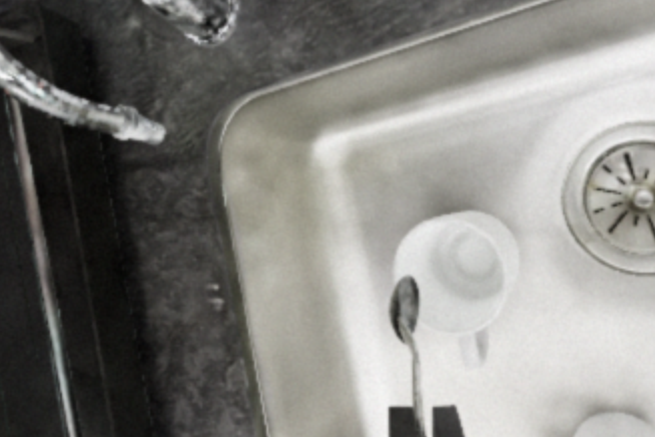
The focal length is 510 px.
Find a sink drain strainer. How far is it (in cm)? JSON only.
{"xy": [629, 199], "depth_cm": 40.5}
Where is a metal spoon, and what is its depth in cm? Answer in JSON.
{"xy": [407, 295], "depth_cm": 29.3}
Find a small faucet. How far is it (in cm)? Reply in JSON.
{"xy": [219, 9], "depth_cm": 31.6}
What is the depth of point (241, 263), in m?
0.344
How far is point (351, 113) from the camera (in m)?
0.431
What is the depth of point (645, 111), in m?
0.381
